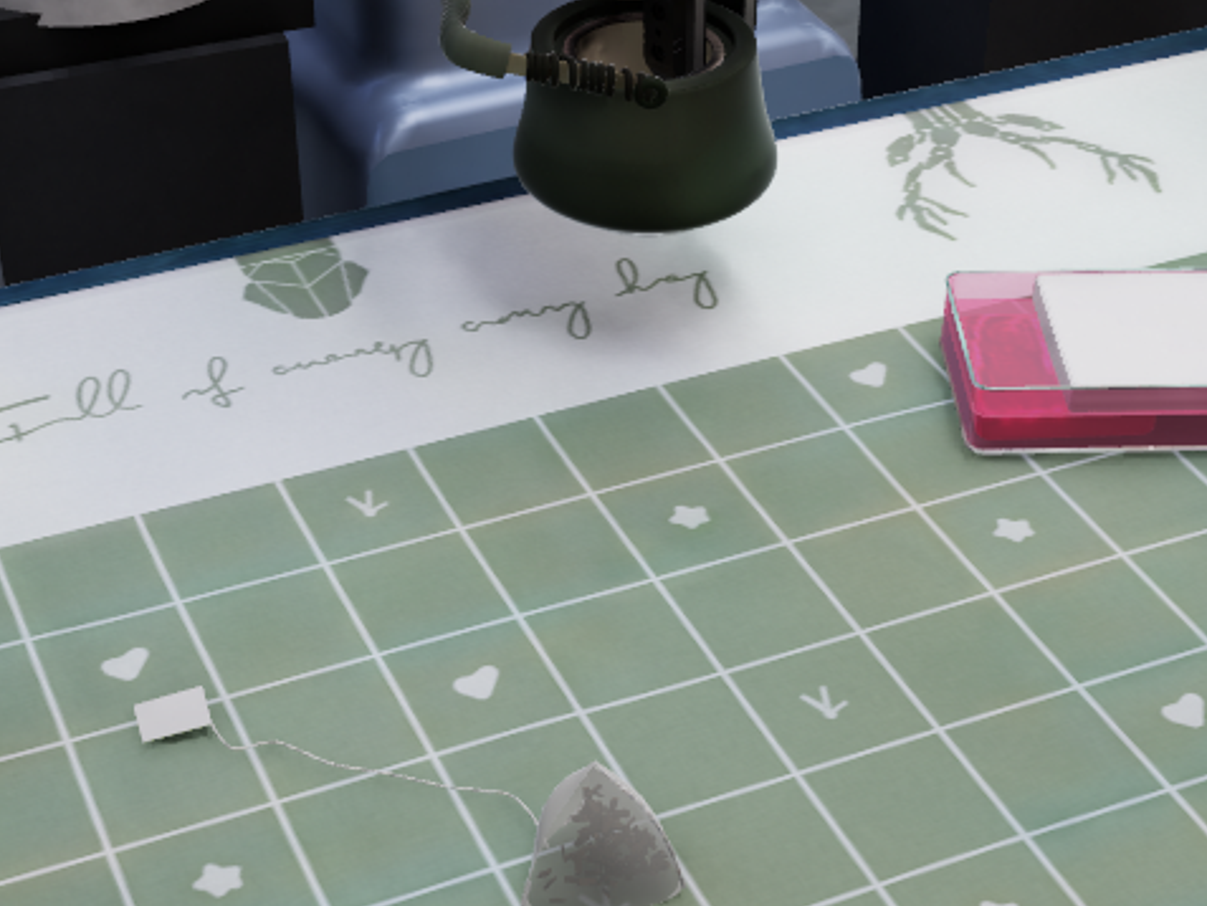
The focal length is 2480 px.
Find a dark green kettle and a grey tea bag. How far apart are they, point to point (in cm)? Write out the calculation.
Dark green kettle: pixel (598, 125), depth ≈ 85.2 cm
Grey tea bag: pixel (600, 851), depth ≈ 67.0 cm
Gap in the image plane ≈ 22.3 cm
Depth gap = 85.2 - 67.0 = 18.2 cm
Distance = √(gap in the image plane² + depth gap²) = √(22.3² + 18.2²) = 28.8 cm
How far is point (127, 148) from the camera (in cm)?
111.0
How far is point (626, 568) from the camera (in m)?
0.802
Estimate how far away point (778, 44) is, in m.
1.247
